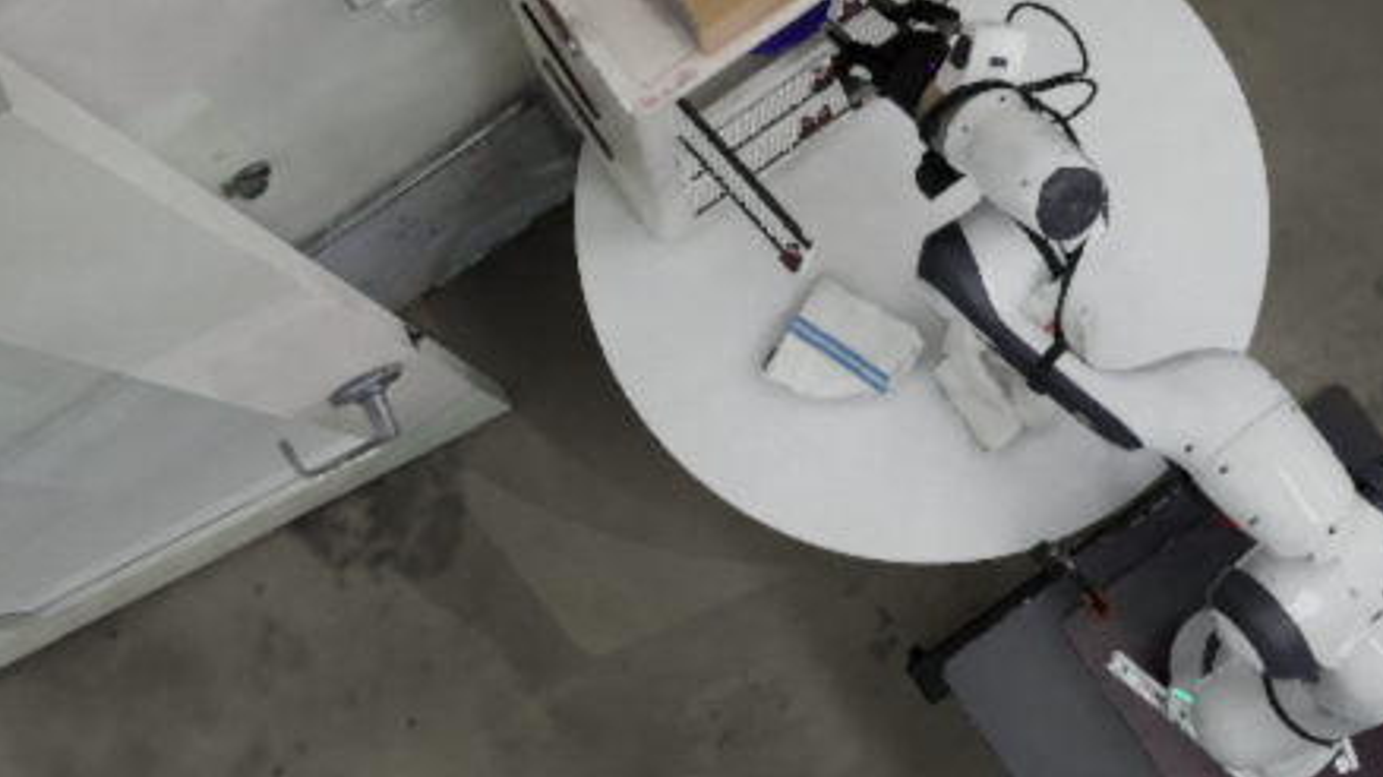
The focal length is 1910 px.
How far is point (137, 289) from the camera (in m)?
1.381
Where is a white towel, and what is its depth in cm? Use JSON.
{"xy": [835, 361], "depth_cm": 244.1}
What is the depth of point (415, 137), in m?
2.564
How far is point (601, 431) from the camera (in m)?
3.194
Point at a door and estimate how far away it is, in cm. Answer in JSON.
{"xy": [89, 399], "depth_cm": 172.6}
